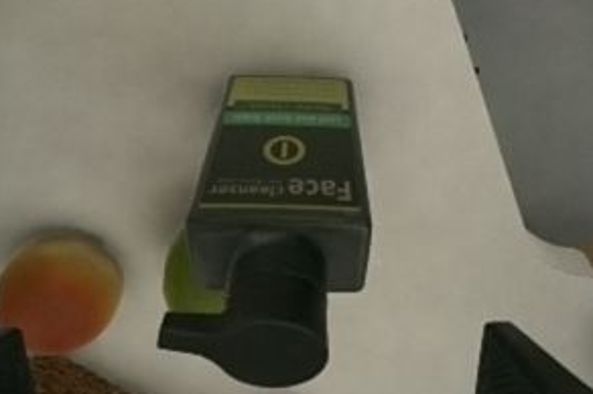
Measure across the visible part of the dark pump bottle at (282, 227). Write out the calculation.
Real span ≈ 6.0 cm
Edge pixels: (189, 206), (369, 248)
Span in the image = √((369 - 189)² + (248 - 206)²) = 185 px
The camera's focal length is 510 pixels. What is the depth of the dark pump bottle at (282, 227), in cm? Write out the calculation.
Depth = focal length × real span / span in the image = 510 × 6.0 / 185 = 16.5 cm
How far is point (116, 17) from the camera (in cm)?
22.6
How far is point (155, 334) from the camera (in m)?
0.359
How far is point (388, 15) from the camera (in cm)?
22.6
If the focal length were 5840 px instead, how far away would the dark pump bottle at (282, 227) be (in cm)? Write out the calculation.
Depth = focal length × real span / span in the image = 5840 × 6.0 / 185 = 189.4 cm
